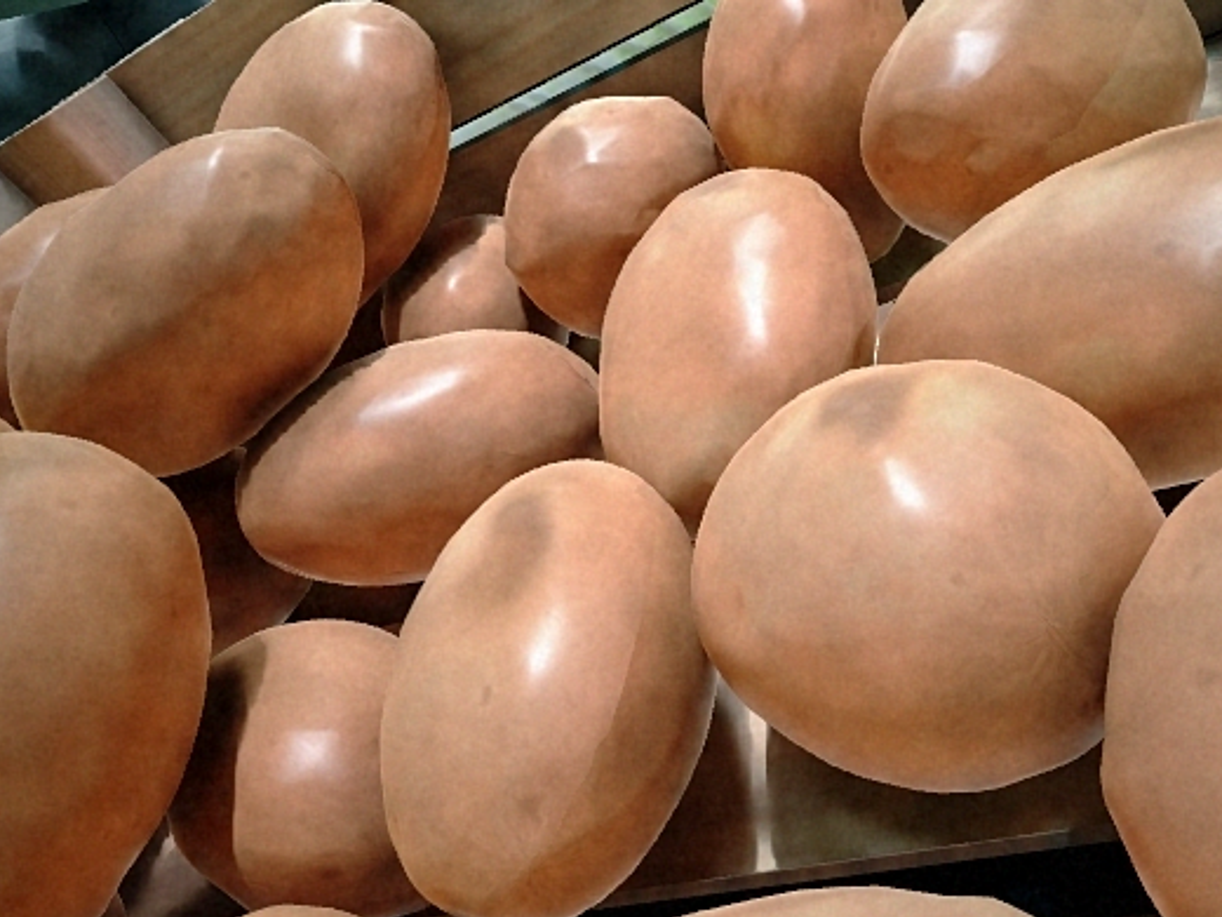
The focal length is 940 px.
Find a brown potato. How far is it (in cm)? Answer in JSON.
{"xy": [908, 631], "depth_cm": 8.5}
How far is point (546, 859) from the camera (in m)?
0.110
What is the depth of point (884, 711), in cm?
8.9
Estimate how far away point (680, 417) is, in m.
0.172
